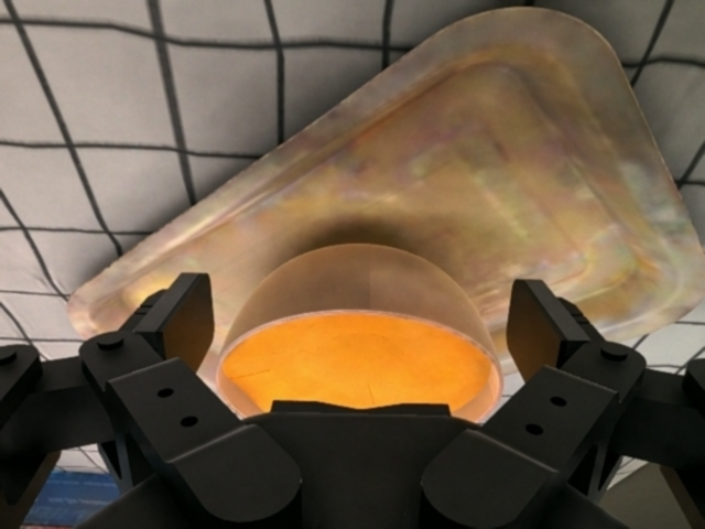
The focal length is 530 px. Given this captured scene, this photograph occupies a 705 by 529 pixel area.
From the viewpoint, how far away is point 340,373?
0.776ft

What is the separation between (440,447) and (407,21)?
0.412 feet

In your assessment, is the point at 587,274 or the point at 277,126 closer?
the point at 277,126

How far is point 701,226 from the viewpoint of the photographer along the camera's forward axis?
8.64 inches

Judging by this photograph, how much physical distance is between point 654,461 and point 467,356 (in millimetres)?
111

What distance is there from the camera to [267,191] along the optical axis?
0.196 meters

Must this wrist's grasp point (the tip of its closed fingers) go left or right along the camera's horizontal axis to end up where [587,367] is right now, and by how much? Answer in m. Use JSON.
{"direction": "right", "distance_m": 0.043}

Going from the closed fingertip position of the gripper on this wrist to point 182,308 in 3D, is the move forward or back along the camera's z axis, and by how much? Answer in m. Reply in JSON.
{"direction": "back", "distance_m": 0.031}

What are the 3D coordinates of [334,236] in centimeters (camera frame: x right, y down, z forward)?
(-0.8, -1.2, 22.7)

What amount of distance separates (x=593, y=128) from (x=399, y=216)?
7.9cm

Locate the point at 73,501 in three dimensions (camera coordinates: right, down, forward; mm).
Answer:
(-254, 216, 480)

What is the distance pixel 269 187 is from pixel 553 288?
0.474 ft

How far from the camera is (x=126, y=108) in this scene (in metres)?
0.183

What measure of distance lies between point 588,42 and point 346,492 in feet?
0.427

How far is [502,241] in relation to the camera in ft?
0.744

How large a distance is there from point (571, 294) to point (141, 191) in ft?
0.657

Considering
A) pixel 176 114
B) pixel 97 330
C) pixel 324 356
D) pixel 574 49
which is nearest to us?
pixel 574 49

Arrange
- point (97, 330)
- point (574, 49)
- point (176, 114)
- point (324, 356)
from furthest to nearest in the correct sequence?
point (97, 330)
point (324, 356)
point (176, 114)
point (574, 49)

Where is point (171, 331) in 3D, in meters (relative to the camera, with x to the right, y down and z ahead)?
(-0.041, 0.015, 0.119)

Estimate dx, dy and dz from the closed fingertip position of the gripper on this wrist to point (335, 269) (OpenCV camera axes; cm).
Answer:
(-0.8, -0.8, 3.1)

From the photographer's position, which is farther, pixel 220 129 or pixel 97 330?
pixel 97 330

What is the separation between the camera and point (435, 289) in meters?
0.189

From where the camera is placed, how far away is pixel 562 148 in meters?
0.187

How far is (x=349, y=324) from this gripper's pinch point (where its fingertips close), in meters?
0.049

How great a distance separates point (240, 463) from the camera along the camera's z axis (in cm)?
6.6

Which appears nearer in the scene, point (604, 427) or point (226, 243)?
point (604, 427)

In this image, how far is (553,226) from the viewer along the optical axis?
0.714 ft
